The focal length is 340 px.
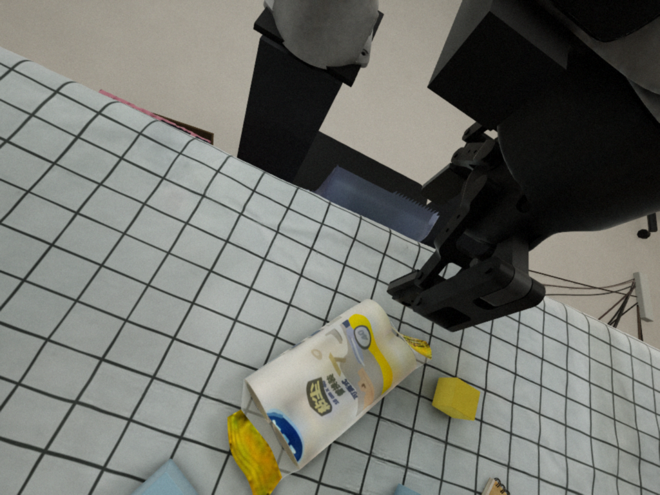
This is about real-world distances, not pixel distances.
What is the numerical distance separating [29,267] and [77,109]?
18.2cm

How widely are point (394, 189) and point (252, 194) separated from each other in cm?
89.3

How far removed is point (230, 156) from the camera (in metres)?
0.427

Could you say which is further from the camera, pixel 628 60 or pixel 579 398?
pixel 579 398

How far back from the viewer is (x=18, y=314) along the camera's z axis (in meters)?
0.295

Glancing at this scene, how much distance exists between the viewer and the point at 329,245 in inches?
16.75

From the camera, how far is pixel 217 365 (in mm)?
338

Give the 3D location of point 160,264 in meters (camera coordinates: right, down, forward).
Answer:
(-0.177, 0.018, 0.350)

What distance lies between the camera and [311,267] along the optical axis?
0.410m

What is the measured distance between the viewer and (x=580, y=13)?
84 mm

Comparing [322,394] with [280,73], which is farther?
[280,73]

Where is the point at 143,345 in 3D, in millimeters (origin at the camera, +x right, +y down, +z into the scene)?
(-179, 93, 321)

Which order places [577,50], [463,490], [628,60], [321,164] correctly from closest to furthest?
[628,60], [577,50], [463,490], [321,164]

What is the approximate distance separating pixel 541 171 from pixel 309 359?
26.1 centimetres

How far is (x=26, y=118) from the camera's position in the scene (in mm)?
351

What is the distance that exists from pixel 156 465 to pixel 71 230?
0.235 meters

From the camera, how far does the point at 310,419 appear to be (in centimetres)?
30.8

